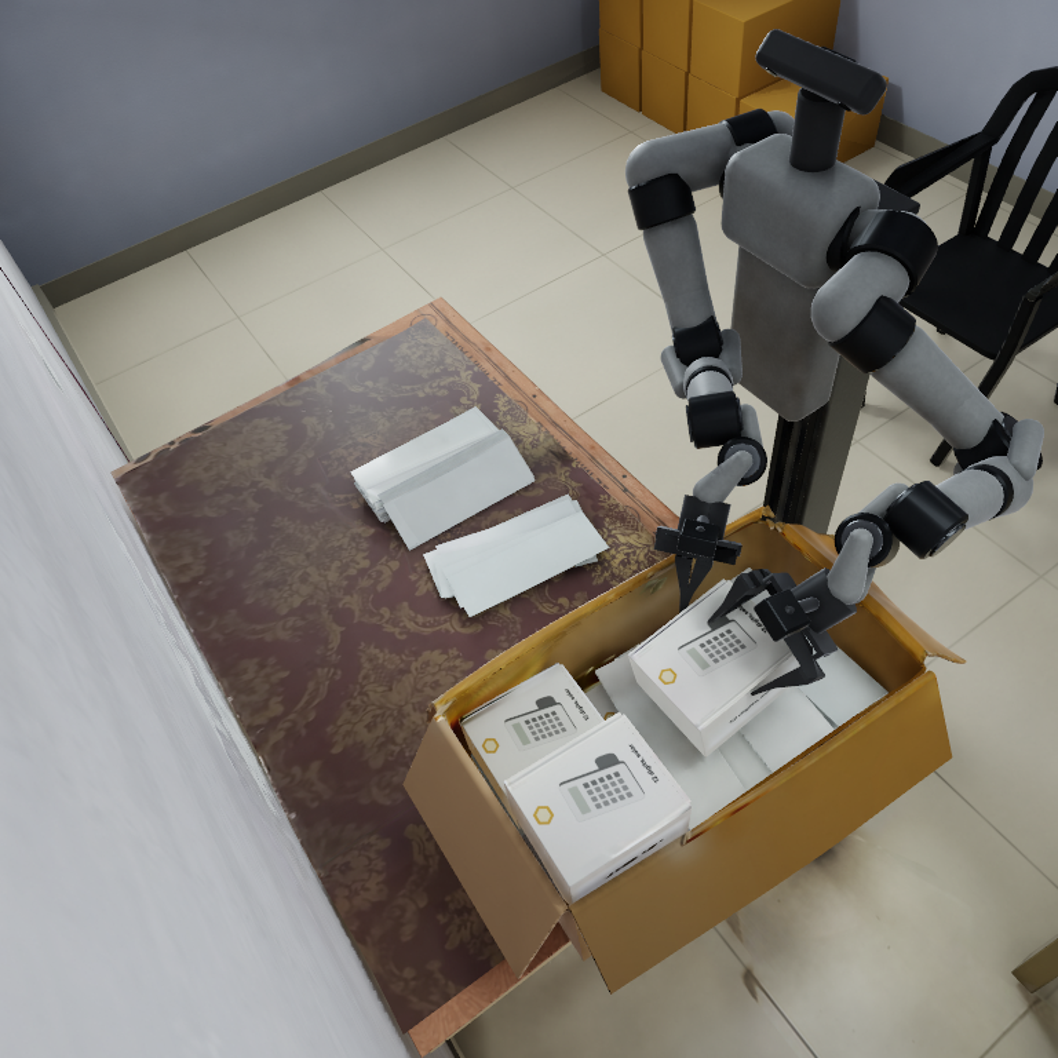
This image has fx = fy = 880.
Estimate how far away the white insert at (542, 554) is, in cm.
144.4
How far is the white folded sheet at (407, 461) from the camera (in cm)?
162.5
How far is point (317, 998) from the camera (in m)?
0.70
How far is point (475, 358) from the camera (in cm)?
177.2
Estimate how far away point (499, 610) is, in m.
1.40
